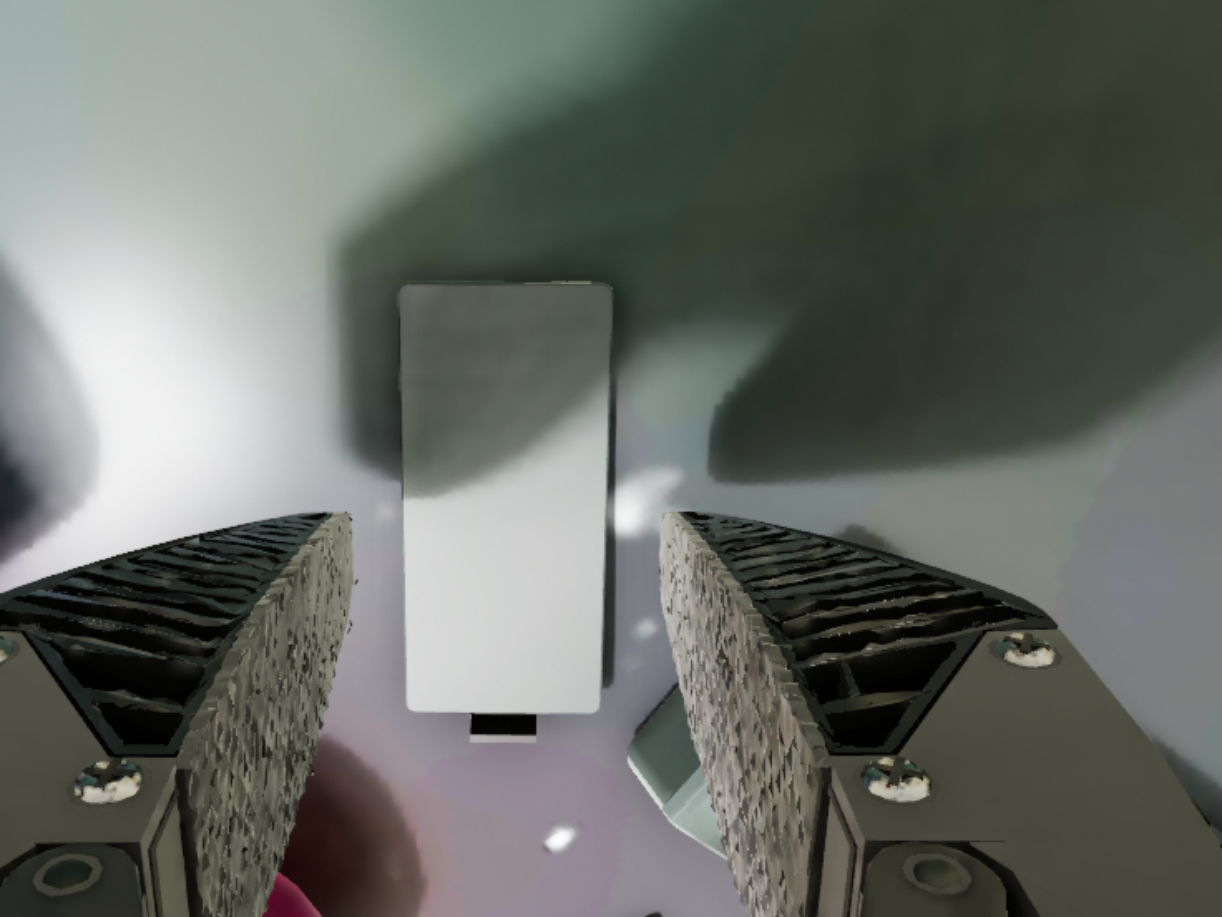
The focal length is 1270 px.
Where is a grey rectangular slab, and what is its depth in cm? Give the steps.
Position in the image: (492, 648)
Opposite edges: (504, 282), (504, 742)
Apparent size = 742 − 282 = 460 px
True size ≈ 6.7 cm
Distance from the camera = focal length × true size / apparent size = 1270 × 6.7 / 460 = 18.5 cm
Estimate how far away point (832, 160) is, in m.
0.162
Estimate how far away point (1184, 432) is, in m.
0.175
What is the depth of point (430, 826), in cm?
19.8
